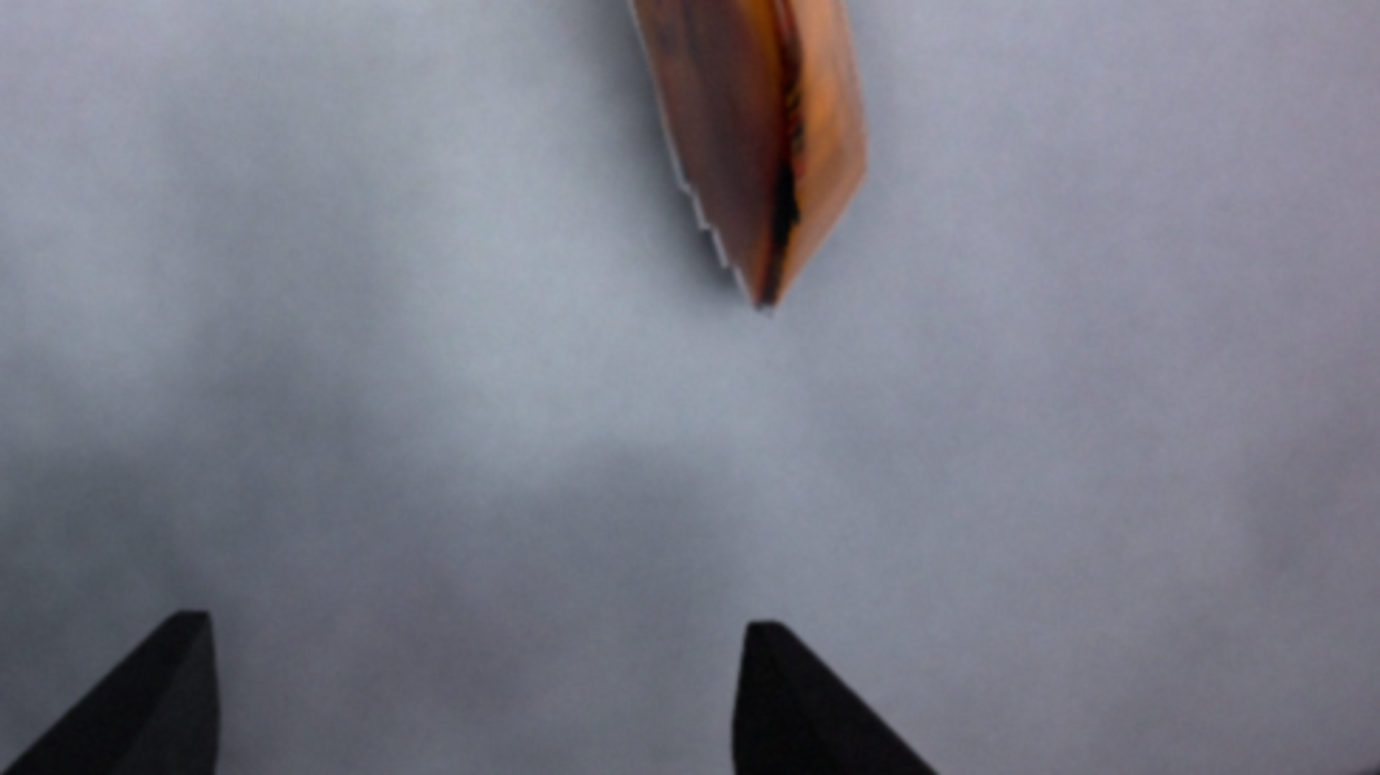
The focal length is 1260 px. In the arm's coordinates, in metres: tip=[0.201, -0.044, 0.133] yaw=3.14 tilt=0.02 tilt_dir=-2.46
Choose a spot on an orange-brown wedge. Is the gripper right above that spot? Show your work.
Orange-brown wedge: pixel (705, 9)
Spot straight below the gripper: (477, 313)
Gap right in the image ≈ 0.022 m
Gap up in the image ≈ 0.047 m
Image right, in the arm's axes = (cos(yaw), sin(yaw)) = (cos(3.14), sin(3.14)) = (-1.000, 0.002)
Image up, in the arm's axes = (-sin(yaw), cos(yaw)) = (-0.002, -1.000)
Move = gap right × image right + gap up × image up = 0.022 × (-1.000, 0.002) + 0.047 × (-0.002, -1.000) = (-0.022, -0.047) m
Target = tip + move = (0.201, -0.044) + (-0.022, -0.047) = (0.179, -0.091) m
Distance to move = √((-0.022)² + (-0.047)²) = 0.052 m
Lined up (within 0.02 m)? 0.052 ≥ 0.02, so no
